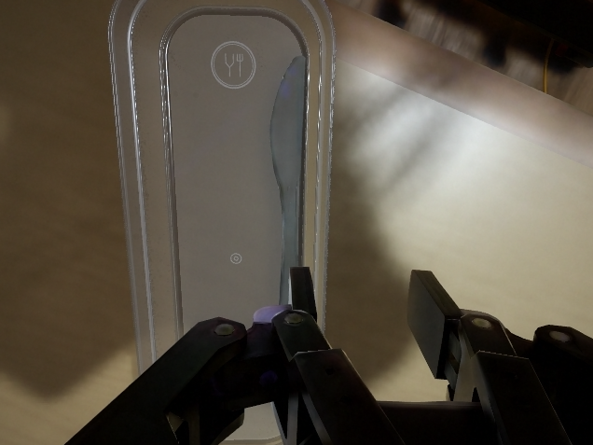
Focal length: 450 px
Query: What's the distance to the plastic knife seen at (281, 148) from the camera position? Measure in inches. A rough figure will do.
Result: 9 in.
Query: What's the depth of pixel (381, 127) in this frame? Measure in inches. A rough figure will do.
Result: 9 in.
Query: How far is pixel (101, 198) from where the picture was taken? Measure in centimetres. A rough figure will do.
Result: 23 cm.
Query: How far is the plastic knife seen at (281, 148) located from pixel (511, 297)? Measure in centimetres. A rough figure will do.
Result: 15 cm.
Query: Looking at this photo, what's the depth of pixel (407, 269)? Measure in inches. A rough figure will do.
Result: 10 in.
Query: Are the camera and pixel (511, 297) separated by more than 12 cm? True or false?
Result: True.
